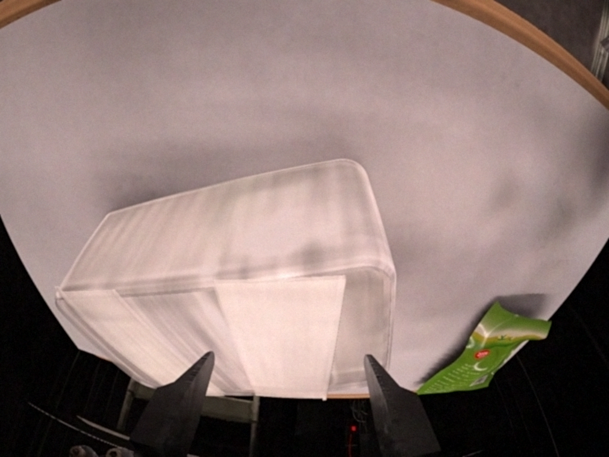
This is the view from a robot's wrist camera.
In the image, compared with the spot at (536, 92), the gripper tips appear lower.
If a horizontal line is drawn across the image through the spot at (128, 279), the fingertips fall below it.
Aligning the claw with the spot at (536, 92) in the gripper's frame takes 179 mm right and 148 mm up.
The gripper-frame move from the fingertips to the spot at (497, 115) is 144 mm right, 124 mm up and 69 mm forward.
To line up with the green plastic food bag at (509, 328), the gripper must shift right.
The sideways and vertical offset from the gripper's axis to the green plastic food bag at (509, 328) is 265 mm right and 103 mm down.
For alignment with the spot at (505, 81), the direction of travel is right.
